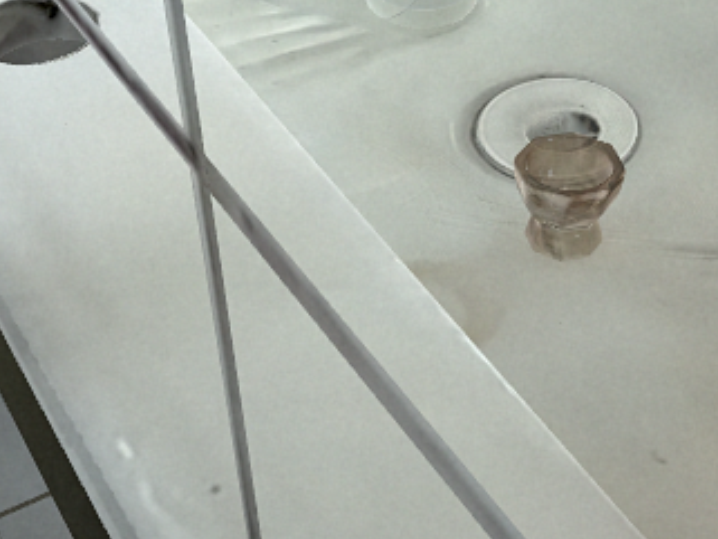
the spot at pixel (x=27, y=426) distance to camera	336 mm
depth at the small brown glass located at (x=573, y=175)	476 mm
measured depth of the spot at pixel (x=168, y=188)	333 mm
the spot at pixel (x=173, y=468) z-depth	265 mm
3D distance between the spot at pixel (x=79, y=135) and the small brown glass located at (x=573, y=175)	191 mm
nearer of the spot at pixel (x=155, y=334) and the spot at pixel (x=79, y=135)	The spot at pixel (x=155, y=334)
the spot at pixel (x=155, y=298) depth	307 mm
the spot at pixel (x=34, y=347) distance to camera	286 mm
